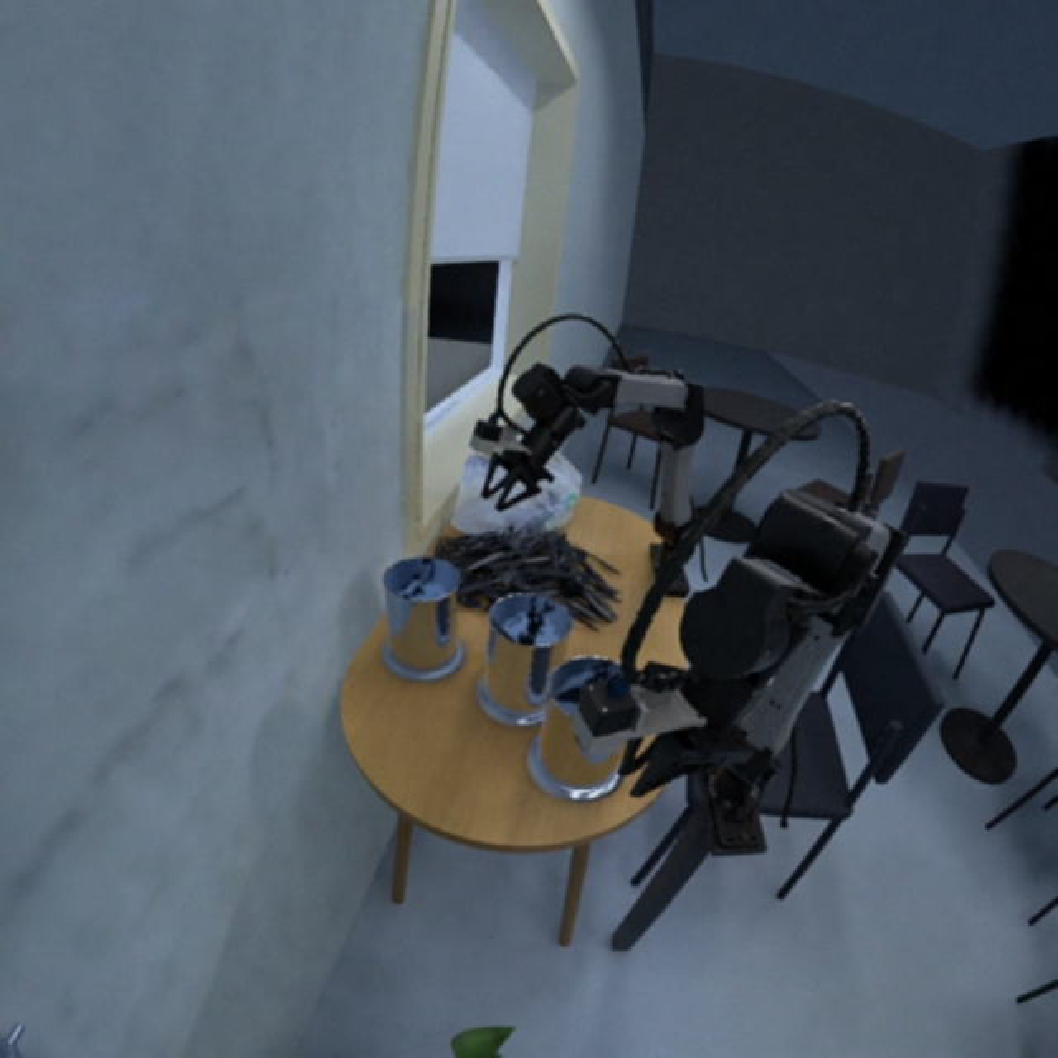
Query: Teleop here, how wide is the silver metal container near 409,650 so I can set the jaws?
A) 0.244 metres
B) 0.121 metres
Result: B
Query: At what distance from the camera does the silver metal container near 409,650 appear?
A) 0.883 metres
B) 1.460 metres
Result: A
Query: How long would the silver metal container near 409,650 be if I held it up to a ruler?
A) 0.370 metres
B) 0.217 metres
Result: B
